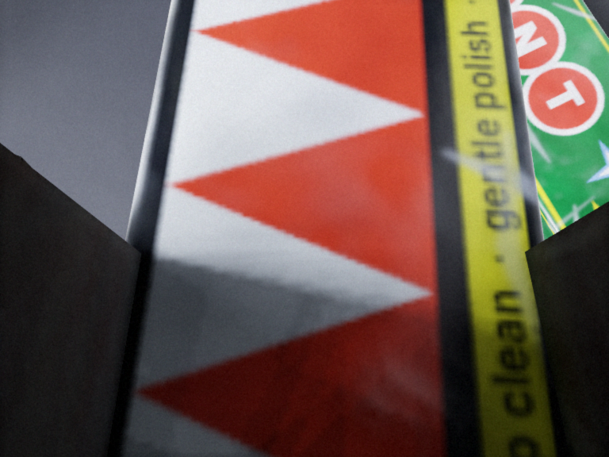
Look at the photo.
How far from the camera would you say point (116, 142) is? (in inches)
10.3 inches.
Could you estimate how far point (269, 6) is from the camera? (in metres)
0.073 metres.
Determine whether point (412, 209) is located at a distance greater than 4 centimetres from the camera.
Yes.
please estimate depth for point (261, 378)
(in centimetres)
5.3 centimetres.
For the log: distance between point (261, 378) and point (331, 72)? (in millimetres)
31 millimetres.
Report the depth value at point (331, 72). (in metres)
0.069 metres.
